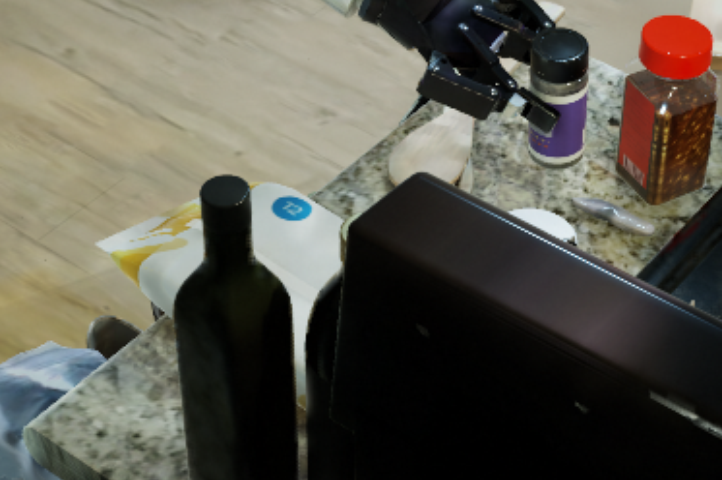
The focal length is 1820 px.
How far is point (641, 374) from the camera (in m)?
0.856
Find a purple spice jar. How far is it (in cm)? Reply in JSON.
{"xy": [539, 146], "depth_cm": 142.1}
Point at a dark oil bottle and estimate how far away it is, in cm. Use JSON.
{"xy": [219, 411], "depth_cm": 112.2}
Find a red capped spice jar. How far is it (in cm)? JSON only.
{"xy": [668, 113], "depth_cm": 139.3}
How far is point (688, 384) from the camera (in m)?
0.851
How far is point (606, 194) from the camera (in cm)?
146.8
